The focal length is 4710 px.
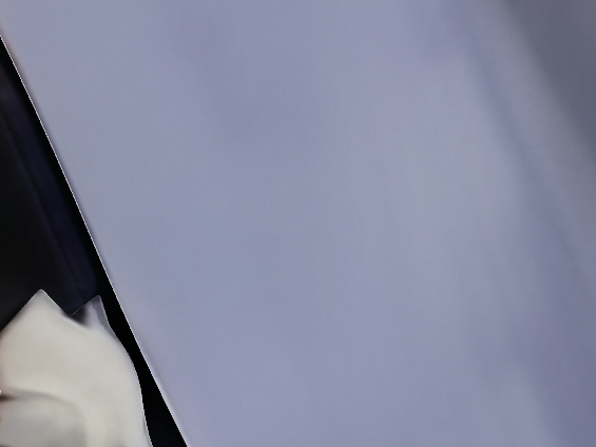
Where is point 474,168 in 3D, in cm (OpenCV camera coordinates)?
(4.4, -1.4, 117.3)

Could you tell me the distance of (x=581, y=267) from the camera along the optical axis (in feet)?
3.758

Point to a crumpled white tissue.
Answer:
(73,370)

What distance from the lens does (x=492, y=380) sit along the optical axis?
3.722ft

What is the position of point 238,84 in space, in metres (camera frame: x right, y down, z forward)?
(-0.015, -0.035, 1.190)

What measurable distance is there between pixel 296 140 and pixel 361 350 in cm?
6.9

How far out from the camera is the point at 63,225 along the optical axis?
117.0cm

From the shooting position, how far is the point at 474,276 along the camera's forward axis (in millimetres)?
1154

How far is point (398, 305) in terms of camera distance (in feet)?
3.766

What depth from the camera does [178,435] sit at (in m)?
1.132

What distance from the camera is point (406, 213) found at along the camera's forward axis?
116.6 cm

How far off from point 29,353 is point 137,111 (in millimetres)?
79

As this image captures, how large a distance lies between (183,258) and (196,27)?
0.250 feet

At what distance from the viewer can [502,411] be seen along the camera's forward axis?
112.8cm
